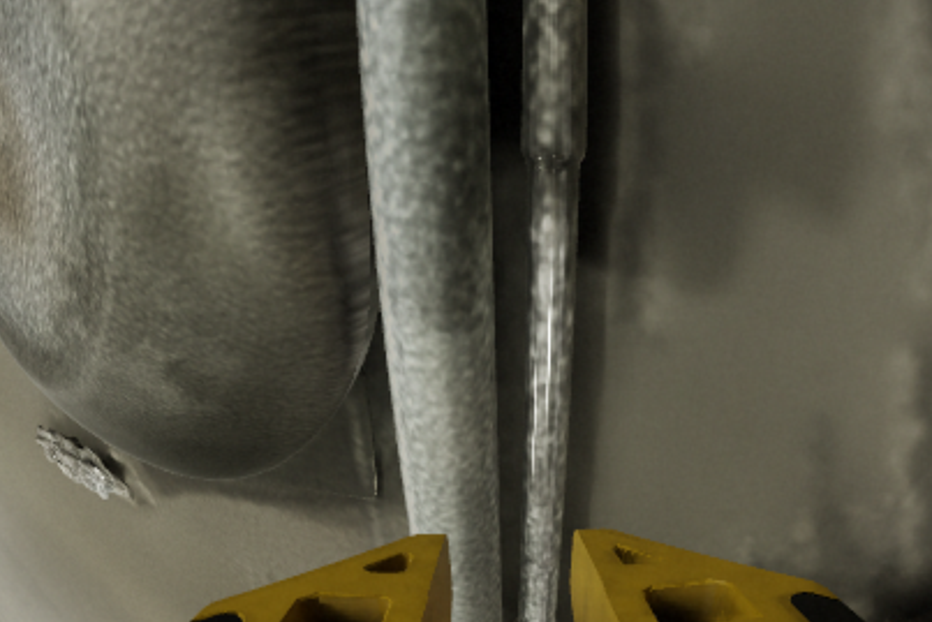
1. How far to go forward till I'm level with the rounded metal dome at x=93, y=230? (in inches)
1.9
2. hmm, the rounded metal dome... left of my hand or right?
left
3. In the wrist camera image, does the gripper need to move up or down to point straight at the rounded metal dome?
up
4. What's the distance to the surface at x=403, y=241 from the camera position? (in inches)
4.6
5. If you want to line up with the surface at x=403, y=241, is it a left or a right move?
left
6. camera image wise should i go up or down to be aiming at the surface at x=403, y=241
up
